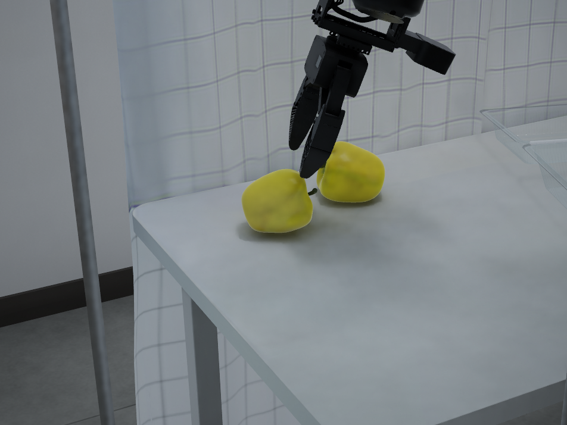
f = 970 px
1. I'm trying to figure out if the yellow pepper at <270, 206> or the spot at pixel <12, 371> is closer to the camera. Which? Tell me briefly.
The yellow pepper at <270, 206>, it seems.
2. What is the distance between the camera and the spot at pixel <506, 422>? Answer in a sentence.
I'd estimate 207.1 centimetres.
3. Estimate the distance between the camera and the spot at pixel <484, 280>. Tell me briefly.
110.3 centimetres from the camera.
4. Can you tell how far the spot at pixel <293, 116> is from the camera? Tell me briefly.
Around 124.0 centimetres.
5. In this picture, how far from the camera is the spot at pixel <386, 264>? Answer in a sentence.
I'd estimate 114.3 centimetres.
